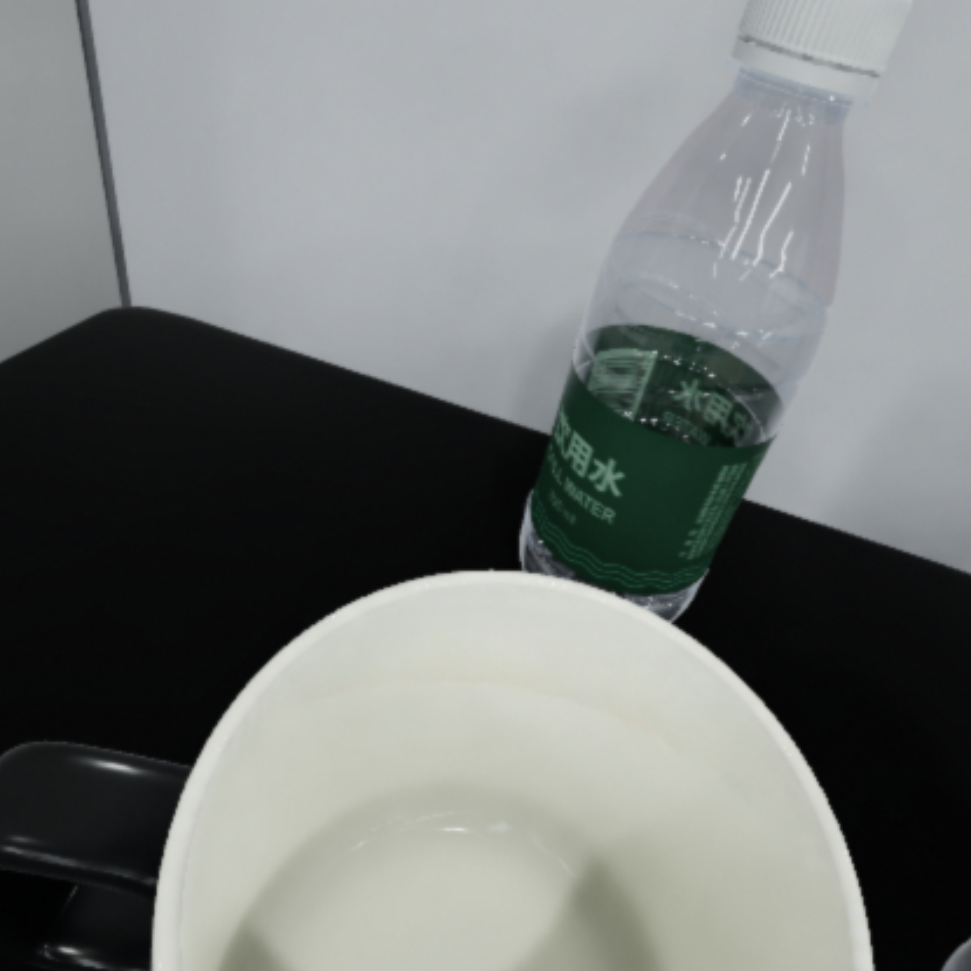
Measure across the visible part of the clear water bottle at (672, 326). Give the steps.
Real size ≈ 5.6 cm
Edge pixels: (589, 298), (809, 373)
Apparent size = sqrt((809 - 589)^2 + (373 - 298)^2) = 232 px
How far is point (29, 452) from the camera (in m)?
0.236
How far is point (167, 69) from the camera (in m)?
0.262
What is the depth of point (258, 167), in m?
0.274
